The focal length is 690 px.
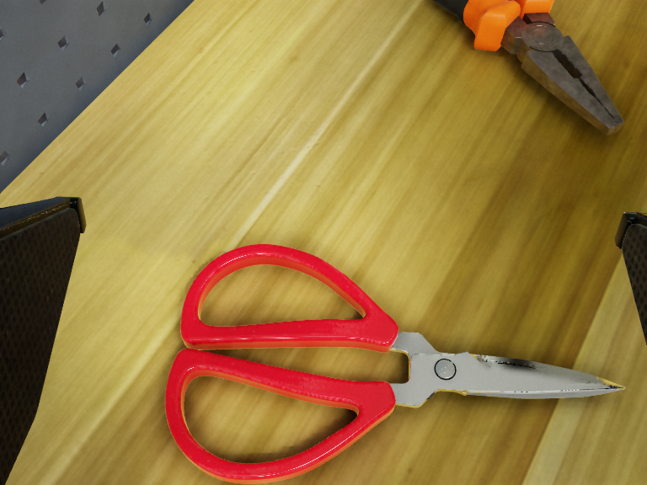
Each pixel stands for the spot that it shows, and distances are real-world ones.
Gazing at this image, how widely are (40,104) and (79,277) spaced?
79 mm

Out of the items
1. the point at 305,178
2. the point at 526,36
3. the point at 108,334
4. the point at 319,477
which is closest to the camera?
the point at 319,477

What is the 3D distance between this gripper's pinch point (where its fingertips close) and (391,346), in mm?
155

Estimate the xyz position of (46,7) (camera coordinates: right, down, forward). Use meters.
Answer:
(-0.108, -0.092, 0.272)

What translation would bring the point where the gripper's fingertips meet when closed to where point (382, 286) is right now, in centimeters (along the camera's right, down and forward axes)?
(1.8, 2.1, 16.6)

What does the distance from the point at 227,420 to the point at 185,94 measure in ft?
0.50

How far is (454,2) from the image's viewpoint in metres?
0.33

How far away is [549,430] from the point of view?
0.25 meters

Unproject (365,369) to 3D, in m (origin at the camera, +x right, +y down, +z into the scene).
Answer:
(0.015, 0.047, 0.255)

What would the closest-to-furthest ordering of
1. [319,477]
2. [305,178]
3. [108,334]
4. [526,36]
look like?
[319,477] < [108,334] < [305,178] < [526,36]

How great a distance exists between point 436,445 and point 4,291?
0.628ft

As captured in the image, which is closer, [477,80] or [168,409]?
[168,409]

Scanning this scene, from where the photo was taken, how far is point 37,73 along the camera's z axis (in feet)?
0.93

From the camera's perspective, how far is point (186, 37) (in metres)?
0.34

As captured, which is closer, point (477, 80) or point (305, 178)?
point (305, 178)

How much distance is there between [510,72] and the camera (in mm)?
330

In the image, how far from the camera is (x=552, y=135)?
31.2 centimetres

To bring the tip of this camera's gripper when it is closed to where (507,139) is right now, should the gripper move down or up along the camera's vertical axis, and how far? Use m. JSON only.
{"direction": "up", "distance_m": 0.042}

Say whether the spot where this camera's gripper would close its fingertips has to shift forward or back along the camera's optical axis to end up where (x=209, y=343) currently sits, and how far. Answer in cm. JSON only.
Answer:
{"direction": "forward", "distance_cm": 14.5}

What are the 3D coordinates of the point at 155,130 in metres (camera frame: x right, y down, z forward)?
(-0.075, -0.050, 0.308)

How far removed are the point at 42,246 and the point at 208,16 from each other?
280mm

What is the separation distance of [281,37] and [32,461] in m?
0.22

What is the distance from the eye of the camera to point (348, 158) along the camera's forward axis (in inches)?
11.92

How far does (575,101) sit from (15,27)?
23.1 cm

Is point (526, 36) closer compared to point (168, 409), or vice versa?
point (168, 409)

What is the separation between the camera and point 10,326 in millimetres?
81

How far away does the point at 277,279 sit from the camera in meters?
0.27
